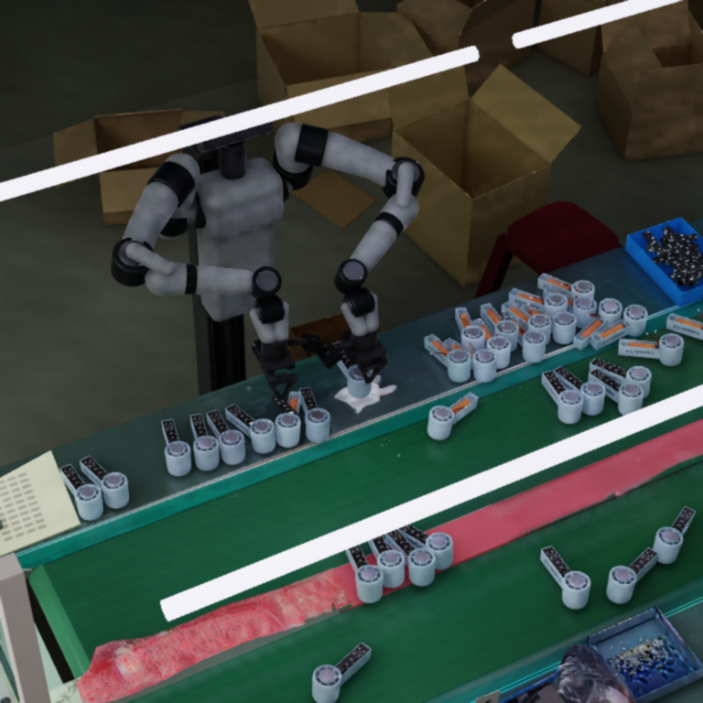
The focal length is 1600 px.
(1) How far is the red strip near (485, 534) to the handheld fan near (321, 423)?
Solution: ~0.45 metres
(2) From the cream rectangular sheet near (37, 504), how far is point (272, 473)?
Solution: ~0.52 metres
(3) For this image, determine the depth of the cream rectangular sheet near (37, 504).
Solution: ~3.50 metres
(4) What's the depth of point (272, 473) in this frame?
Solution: ~3.58 metres
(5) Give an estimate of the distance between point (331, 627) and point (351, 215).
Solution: ~2.32 metres
